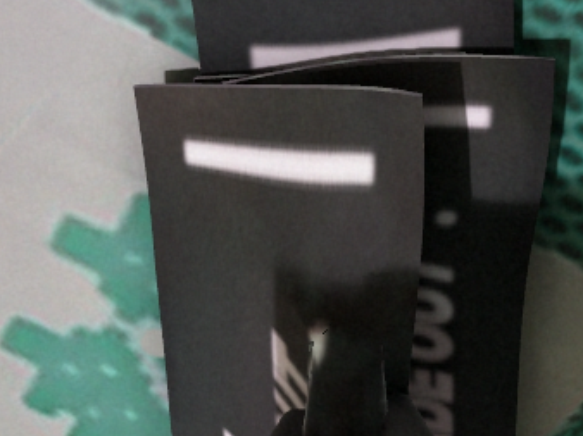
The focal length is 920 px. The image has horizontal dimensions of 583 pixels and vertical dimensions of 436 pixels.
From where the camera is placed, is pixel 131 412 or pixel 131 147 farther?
pixel 131 412

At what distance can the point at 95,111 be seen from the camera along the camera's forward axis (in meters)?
0.13

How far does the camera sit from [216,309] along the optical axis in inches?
4.93

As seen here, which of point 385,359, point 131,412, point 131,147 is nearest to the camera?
point 385,359

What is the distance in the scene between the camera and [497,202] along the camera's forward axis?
119 mm

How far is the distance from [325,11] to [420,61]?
1.3cm

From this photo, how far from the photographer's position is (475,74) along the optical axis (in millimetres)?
111

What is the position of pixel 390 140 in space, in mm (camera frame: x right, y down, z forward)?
(11, -9, 102)

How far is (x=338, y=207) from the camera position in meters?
0.11

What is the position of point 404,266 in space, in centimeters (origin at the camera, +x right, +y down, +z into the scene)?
(1.3, 0.5, 10.3)

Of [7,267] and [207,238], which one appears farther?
[7,267]

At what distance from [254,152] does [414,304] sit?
2.7 cm

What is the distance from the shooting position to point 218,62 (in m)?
0.12

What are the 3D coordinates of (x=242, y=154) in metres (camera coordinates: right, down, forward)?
(-0.006, -0.008, 0.112)

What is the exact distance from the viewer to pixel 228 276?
0.12 m

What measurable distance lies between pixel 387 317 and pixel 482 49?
3.6cm

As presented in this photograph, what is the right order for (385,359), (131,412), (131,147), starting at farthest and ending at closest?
(131,412) → (131,147) → (385,359)

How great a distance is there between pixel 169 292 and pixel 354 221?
0.120 ft

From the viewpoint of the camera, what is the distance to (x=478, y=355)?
0.13 meters

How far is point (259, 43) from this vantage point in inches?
4.54

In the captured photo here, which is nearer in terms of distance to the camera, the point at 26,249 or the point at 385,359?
the point at 385,359
